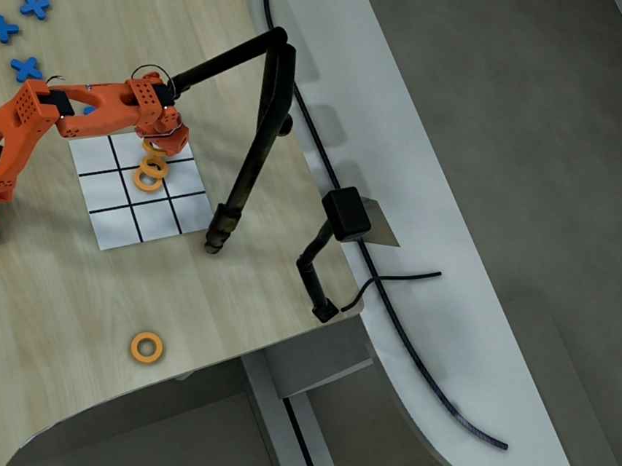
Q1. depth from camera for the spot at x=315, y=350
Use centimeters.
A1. 149.7 centimetres.

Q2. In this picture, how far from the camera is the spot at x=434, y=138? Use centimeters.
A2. 234.6 centimetres.

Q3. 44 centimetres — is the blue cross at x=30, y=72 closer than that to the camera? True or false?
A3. False.

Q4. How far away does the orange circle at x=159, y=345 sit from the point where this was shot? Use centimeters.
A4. 92.8 centimetres.

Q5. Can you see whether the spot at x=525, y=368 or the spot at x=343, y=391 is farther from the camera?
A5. The spot at x=343, y=391.

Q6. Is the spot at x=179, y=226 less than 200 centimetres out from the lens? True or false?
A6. True.

